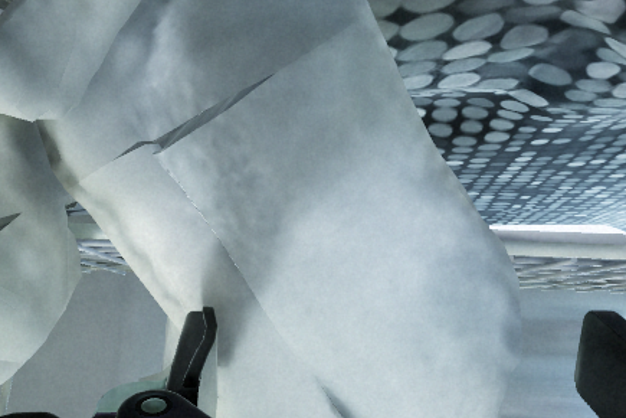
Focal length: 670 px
**Looking through the wrist camera, do I go up or down to face point (28,144) head-on?
[a] up
[b] down**
[a]

**How far in the gripper's pointing direction does the wire rack located at (546,271) lie beyond the fingertips?
[a] 18.1 centimeters
[b] 38.0 centimeters**
[a]

**How far forward until the jaws are level with point (28,144)?
[a] 8.9 centimeters
[b] 4.8 centimeters
[c] 16.5 centimeters
[d] 2.6 centimeters**
[d]

